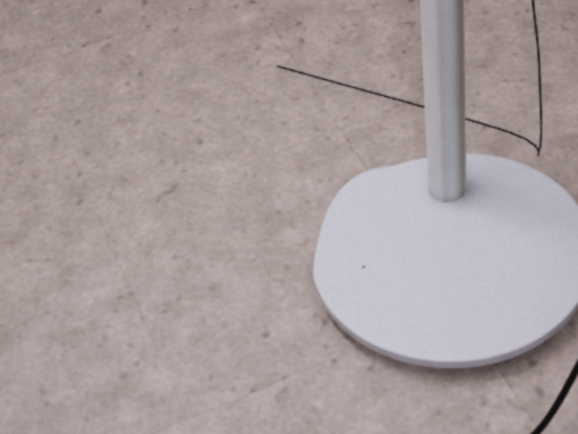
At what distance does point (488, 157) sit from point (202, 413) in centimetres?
64.2

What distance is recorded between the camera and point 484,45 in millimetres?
2394

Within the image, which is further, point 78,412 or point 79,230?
point 79,230

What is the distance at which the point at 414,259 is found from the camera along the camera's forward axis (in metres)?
2.01

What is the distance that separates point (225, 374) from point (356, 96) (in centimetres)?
63.2

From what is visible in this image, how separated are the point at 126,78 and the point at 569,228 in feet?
2.97

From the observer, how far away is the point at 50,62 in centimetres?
249.7

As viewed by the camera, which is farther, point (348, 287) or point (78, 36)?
point (78, 36)

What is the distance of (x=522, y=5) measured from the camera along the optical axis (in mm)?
2457

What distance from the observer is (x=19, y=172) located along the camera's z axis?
230.4 centimetres

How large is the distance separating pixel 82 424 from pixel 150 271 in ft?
0.98

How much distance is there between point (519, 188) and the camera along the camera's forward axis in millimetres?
2081

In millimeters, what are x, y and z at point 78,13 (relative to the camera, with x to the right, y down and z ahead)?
(-421, -405, 2588)

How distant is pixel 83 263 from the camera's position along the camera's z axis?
84.39 inches

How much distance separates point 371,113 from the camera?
90.76 inches

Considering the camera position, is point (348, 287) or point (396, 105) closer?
point (348, 287)

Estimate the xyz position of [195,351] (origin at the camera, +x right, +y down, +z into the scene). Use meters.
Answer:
(-0.145, 0.208, 1.997)
